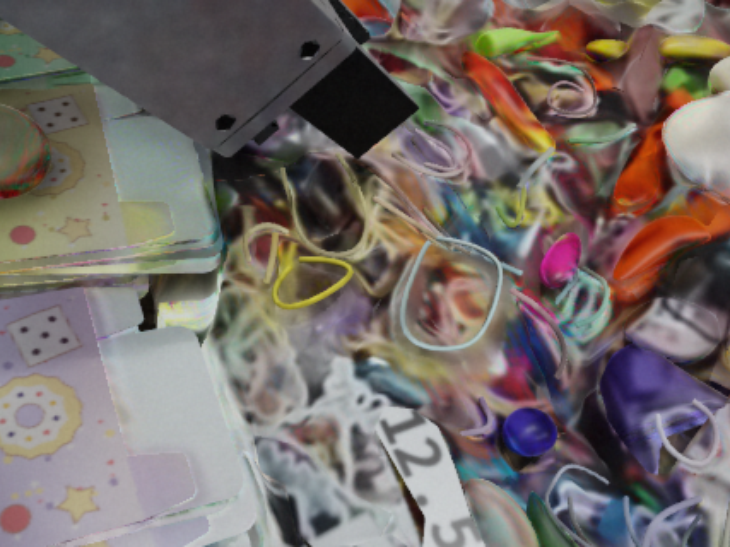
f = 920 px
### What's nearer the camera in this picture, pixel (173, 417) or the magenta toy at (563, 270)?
pixel (173, 417)

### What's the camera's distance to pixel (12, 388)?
27.5 centimetres

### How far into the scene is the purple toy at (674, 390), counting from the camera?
34.2 centimetres

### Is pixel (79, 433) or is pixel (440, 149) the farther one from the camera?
pixel (440, 149)

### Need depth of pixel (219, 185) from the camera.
35.1 centimetres

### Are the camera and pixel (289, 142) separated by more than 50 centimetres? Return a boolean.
false

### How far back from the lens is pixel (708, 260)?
36.6 centimetres

